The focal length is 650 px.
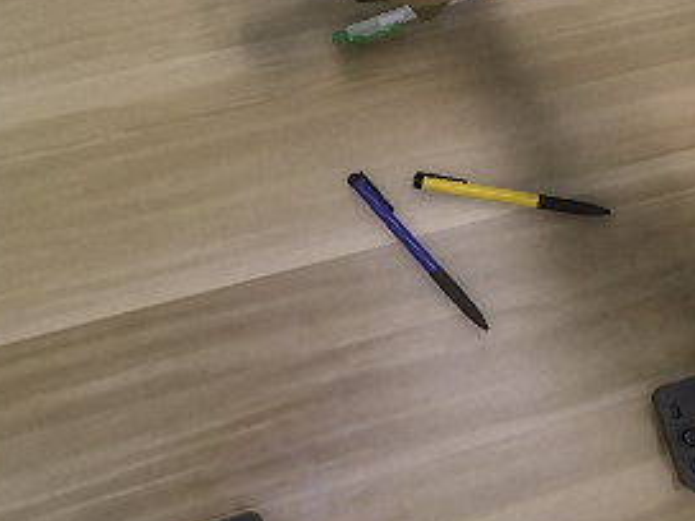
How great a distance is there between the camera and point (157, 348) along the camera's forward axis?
46.7cm

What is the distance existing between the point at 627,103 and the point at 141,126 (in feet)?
1.191

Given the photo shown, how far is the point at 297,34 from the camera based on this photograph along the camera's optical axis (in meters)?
0.499

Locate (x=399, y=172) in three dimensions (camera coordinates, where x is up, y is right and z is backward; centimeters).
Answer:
(6.6, 4.2, -47.3)

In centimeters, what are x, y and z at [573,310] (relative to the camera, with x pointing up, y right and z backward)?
(-3.4, 16.3, -44.5)

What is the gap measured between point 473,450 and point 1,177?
1.235 ft

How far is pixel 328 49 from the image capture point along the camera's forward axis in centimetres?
49.5

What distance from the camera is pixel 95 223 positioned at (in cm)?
48.6

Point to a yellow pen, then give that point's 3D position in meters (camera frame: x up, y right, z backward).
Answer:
(563, 203), at (0.042, 0.158, -0.448)

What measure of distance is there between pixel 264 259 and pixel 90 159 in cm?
14.4

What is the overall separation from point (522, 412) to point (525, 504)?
5.8cm

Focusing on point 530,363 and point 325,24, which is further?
point 325,24

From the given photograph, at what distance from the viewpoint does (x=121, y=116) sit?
49.8 centimetres

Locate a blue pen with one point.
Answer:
(407, 236)

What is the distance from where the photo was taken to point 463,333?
0.449m

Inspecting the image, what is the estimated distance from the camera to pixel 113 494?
0.453m

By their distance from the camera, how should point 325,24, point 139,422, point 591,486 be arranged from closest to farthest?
point 591,486, point 139,422, point 325,24

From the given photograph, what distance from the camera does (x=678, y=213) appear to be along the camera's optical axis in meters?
0.449
